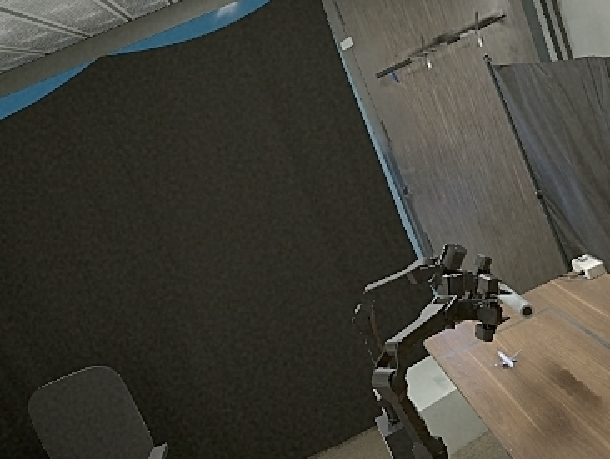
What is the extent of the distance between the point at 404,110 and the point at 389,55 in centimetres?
28.2

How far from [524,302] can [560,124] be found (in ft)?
2.694

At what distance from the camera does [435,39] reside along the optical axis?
3.963 m

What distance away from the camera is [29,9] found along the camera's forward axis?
2301mm

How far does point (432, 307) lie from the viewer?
2047 mm

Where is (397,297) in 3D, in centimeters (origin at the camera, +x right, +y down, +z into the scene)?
(49.6, 36.6, 414.3)

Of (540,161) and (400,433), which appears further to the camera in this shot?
(540,161)

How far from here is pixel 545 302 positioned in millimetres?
2824

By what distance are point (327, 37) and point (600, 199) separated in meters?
1.745

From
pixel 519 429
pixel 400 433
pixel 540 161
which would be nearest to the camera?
pixel 519 429

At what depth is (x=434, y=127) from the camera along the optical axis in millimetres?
4048

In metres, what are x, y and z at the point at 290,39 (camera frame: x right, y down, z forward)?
(-0.061, -0.907, 3.834)

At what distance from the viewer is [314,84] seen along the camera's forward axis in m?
3.879

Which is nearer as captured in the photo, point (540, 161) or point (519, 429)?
point (519, 429)

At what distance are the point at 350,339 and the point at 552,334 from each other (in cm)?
171.1

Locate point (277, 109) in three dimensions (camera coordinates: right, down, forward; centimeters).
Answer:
(-12.7, -58.1, 387.7)

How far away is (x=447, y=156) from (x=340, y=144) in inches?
23.04

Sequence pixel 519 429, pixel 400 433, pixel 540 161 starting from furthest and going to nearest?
pixel 540 161 > pixel 400 433 > pixel 519 429

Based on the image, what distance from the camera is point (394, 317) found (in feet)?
13.655

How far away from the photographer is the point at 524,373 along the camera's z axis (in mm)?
2420

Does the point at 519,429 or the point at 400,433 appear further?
the point at 400,433

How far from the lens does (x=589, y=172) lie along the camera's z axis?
8.519 ft

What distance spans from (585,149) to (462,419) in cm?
167.6
